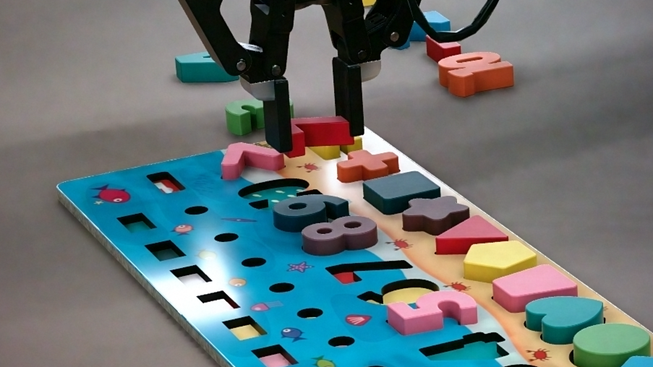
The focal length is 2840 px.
If you measured from the camera, would point (146, 139) or point (372, 333) be closer? Tell me briefly. Comparing point (146, 139) with point (372, 333), the nearer to the camera is point (372, 333).
How far off is point (378, 202) from whoever took this picture? Tell me briefly. Point (378, 202) is at a depth of 1.45 meters.
dist point (451, 53) to point (372, 333)? Tell me briefly. The straight-line distance between point (451, 53) and point (372, 333) is 0.41 meters.
I'd like the distance from the camera to point (641, 274). Tell me briefly. The z-distance from the camera to point (641, 274) is 1.36 meters.
